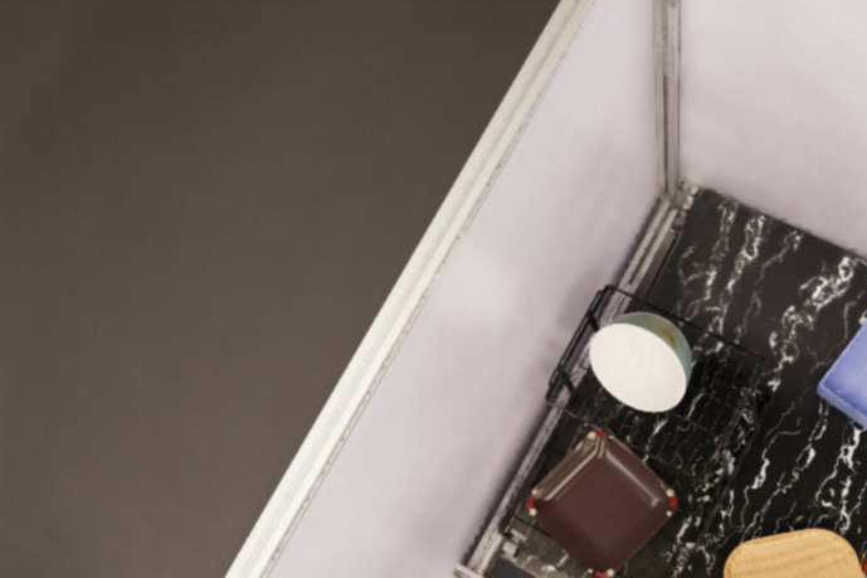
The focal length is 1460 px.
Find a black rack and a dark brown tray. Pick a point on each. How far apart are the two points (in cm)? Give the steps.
Black rack: pixel (527, 480), depth ~ 230.9 cm
Dark brown tray: pixel (578, 513), depth ~ 230.1 cm
Difference in the image plane ~ 9.4 cm
Depth difference = 230.9 - 230.1 = 0.8 cm
Distance = sqrt(difference in the image plane**2 + depth difference**2) = sqrt(9.4**2 + 0.8**2) = 9.4 cm
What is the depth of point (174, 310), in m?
3.342
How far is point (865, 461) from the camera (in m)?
2.291
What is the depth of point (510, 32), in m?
3.468
